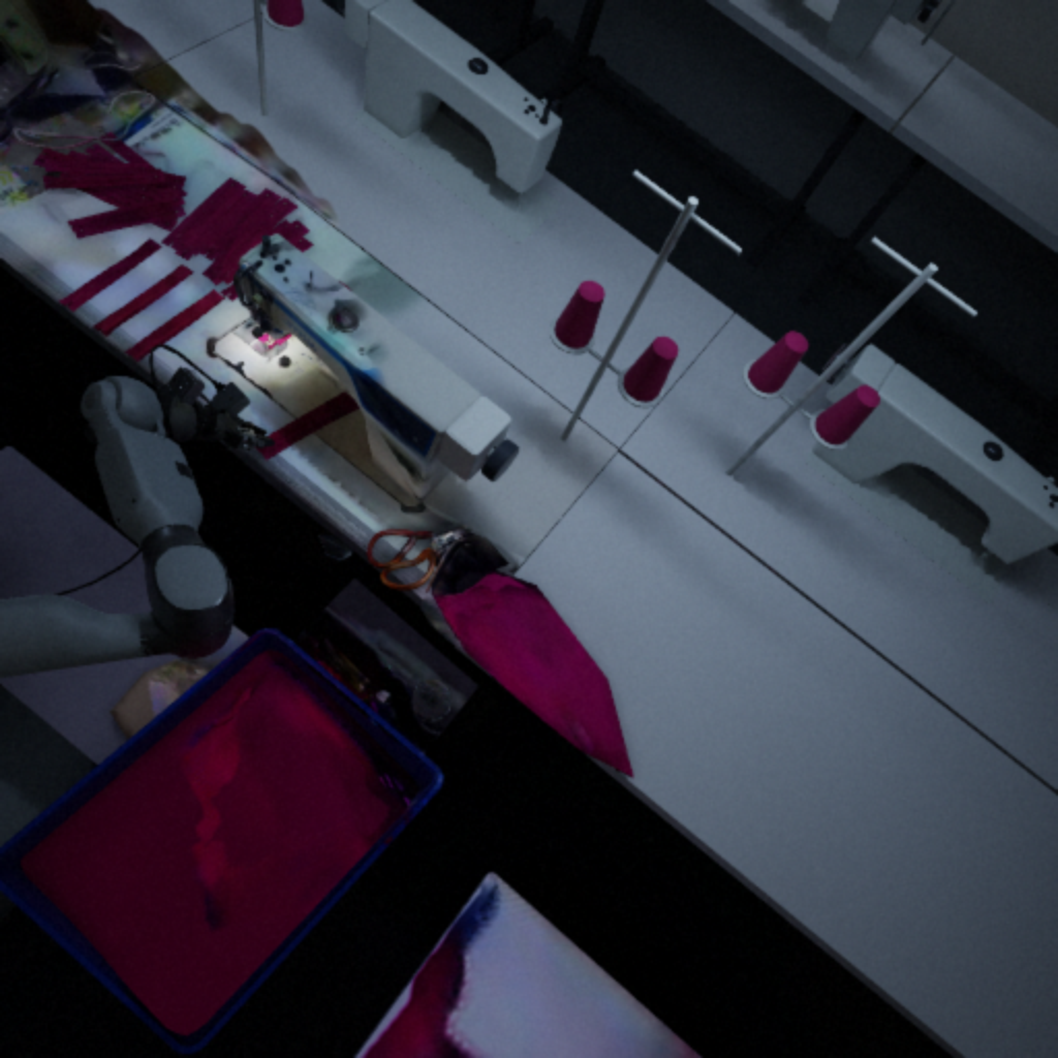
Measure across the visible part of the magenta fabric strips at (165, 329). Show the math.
True size ≈ 20.5 cm
Edges: (130, 355), (218, 293)
Size in the image = sqrt((218 - 130)^2 + (355 - 293)^2) = 108 px
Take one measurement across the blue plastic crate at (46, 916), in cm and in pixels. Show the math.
True size ≈ 44.0 cm
Edges: (124, 741), (320, 921)
Size in the image = sqrt((320 - 124)^2 + (921 - 741)^2) = 266 px
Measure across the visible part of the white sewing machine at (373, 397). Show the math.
True size ≈ 50.5 cm
Edges: (235, 289), (473, 476)
Size in the image = sqrt((473 - 235)^2 + (476 - 289)^2) = 303 px
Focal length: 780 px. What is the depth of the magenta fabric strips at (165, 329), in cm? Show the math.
Distance = focal length * true size / size in the image = 780 * 20.5 / 108 = 148.1 cm
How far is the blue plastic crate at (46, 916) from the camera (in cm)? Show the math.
Distance = focal length * true size / size in the image = 780 * 44.0 / 266 = 129.0 cm
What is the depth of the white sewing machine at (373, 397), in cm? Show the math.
Distance = focal length * true size / size in the image = 780 * 50.5 / 303 = 130.0 cm
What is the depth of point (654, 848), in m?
2.042
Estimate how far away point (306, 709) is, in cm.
143.2
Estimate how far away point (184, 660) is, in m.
1.523
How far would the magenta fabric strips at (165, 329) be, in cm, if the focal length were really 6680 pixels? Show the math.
Distance = focal length * true size / size in the image = 6680 * 20.5 / 108 = 1268.0 cm
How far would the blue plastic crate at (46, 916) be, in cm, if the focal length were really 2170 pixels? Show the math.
Distance = focal length * true size / size in the image = 2170 * 44.0 / 266 = 358.9 cm
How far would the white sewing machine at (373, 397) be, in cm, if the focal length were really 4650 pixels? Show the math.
Distance = focal length * true size / size in the image = 4650 * 50.5 / 303 = 775.0 cm
